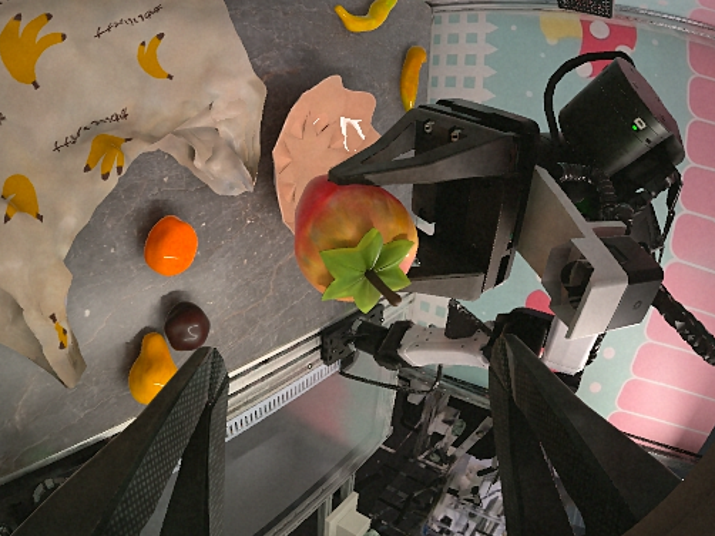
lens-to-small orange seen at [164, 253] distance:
33 centimeters
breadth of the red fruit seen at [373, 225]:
5 centimeters
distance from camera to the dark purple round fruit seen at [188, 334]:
38 centimeters
